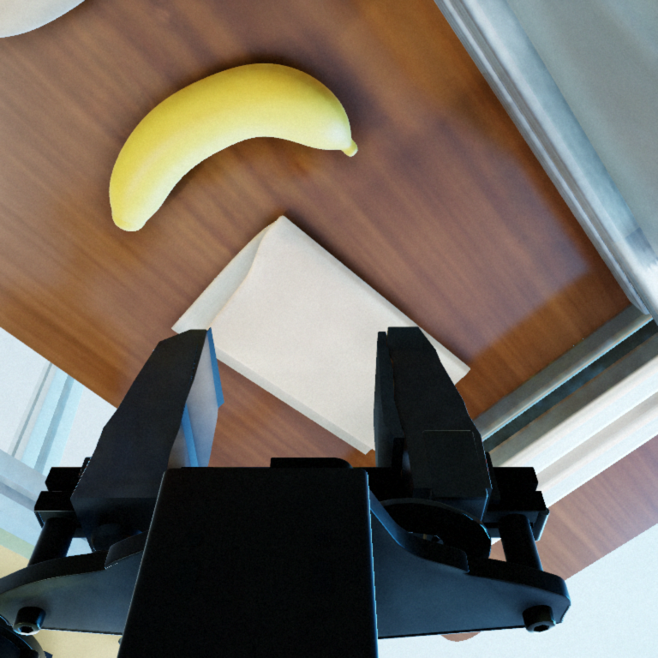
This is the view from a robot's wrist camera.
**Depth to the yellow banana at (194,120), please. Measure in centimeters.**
19.6 cm

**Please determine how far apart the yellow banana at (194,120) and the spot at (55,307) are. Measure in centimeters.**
10.3 cm

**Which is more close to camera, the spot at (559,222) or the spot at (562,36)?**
the spot at (562,36)

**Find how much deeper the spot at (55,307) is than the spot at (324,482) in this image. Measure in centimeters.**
16.8 cm

